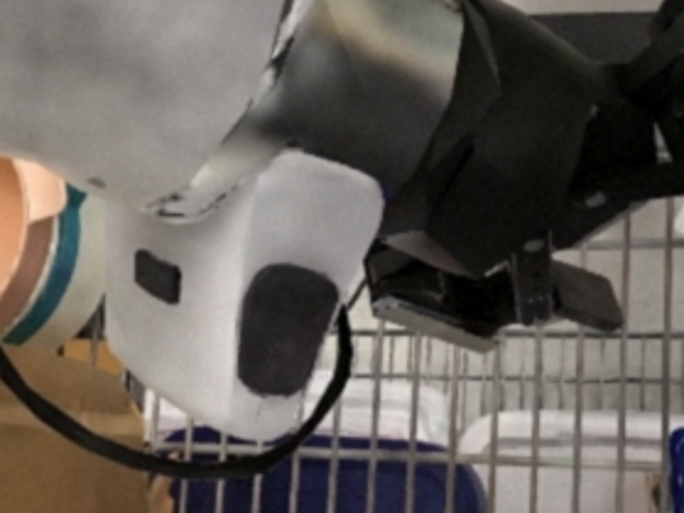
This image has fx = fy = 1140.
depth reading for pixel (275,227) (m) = 0.24
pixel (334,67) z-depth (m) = 0.23
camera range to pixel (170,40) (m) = 0.22
